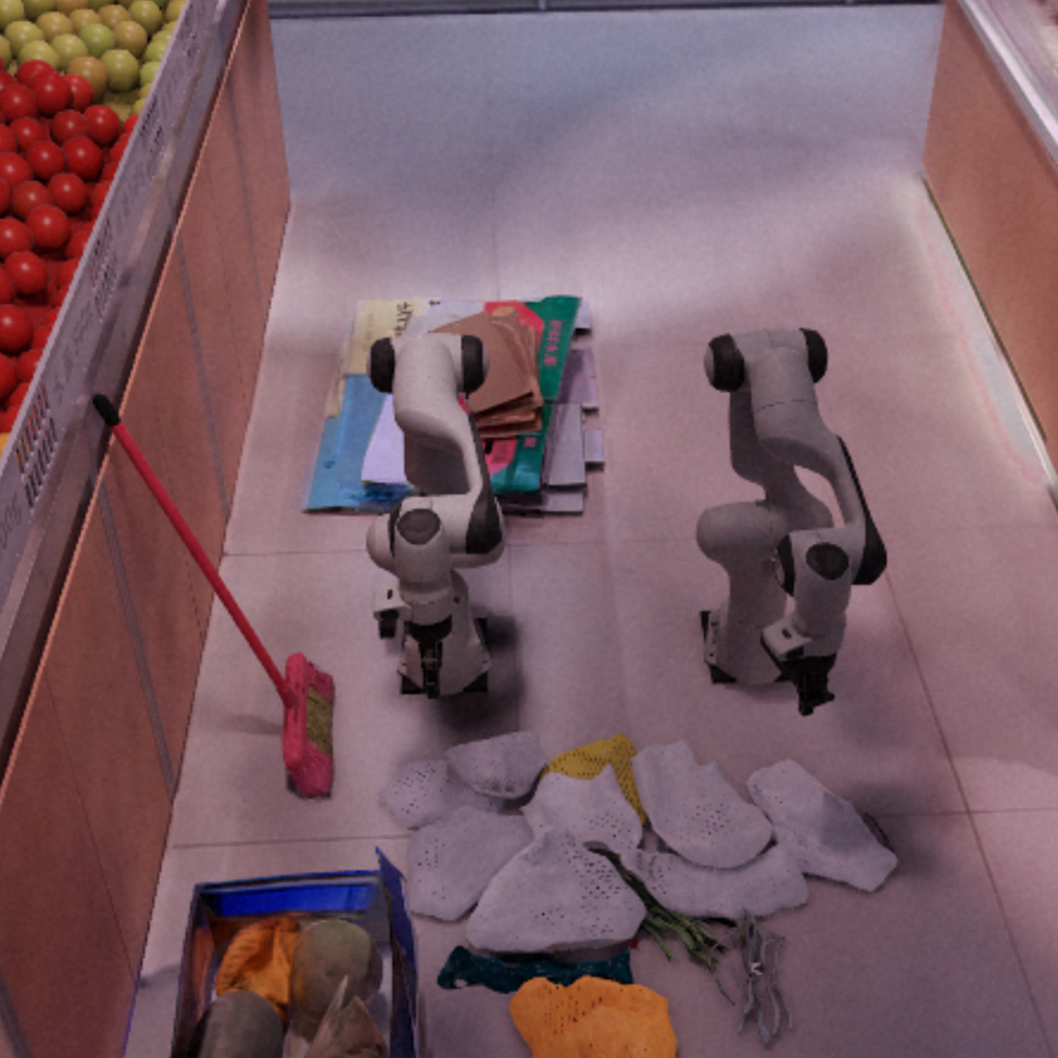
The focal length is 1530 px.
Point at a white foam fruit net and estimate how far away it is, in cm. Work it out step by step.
Location: (861, 868)
Edge pixels: (762, 768), (872, 888)
Size in the image = sqrt((872 - 762)^2 + (888 - 768)^2) = 163 px
Physical size ≈ 30.1 cm
Distance from the camera = focal length * physical size / size in the image = 1530 * 30.1 / 163 = 282.5 cm
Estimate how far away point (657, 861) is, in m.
2.613
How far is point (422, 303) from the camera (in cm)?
406.7
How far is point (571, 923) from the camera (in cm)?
255.8
